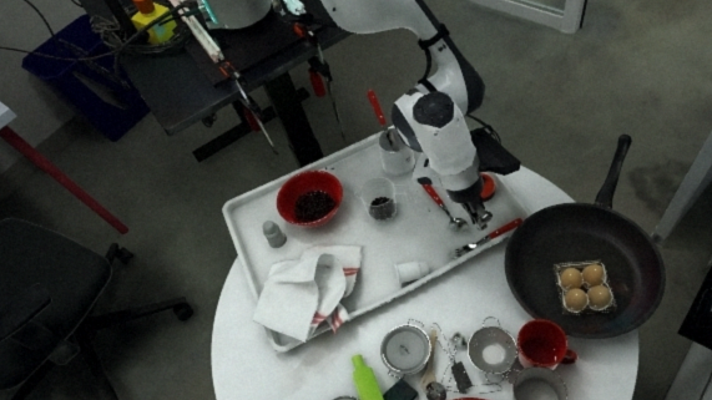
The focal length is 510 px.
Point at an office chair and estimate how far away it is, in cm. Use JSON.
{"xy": [34, 297], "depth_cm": 138.2}
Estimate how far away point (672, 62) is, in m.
2.334
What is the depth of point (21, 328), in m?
1.409
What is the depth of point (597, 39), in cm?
248.1
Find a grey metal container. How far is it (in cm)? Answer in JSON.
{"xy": [531, 386], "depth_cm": 98.0}
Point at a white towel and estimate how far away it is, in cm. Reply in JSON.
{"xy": [303, 282], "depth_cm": 107.1}
